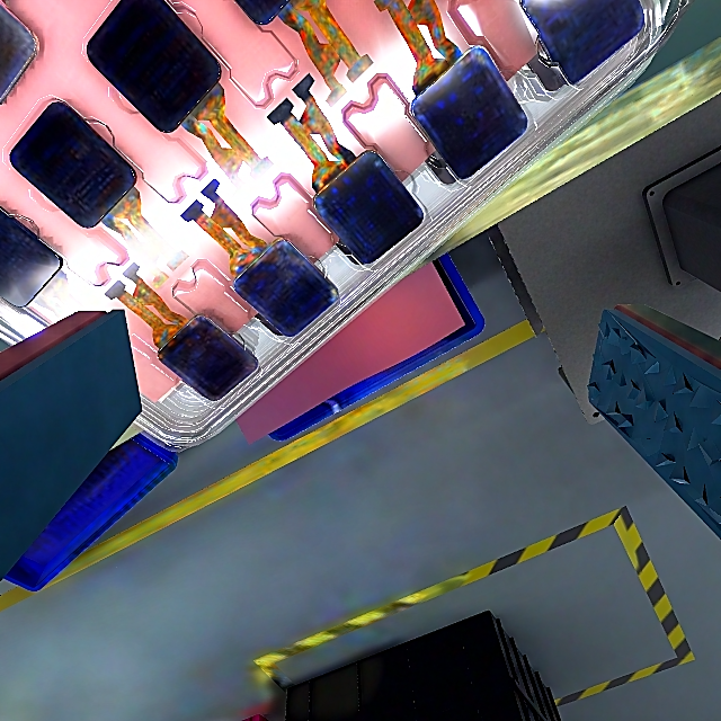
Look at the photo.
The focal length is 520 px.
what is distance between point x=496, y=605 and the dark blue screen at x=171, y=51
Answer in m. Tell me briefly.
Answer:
I get 1.79 m.
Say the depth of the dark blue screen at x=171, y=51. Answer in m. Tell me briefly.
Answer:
Maybe 0.19 m.
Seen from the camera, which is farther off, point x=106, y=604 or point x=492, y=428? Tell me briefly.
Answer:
It would be point x=106, y=604.
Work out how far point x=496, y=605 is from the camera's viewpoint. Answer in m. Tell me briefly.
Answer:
Depth: 1.66 m.
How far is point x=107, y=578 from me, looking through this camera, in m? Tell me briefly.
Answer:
I'd say 1.50 m.
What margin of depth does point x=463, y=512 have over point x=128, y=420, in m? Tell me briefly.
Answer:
1.35 m farther.
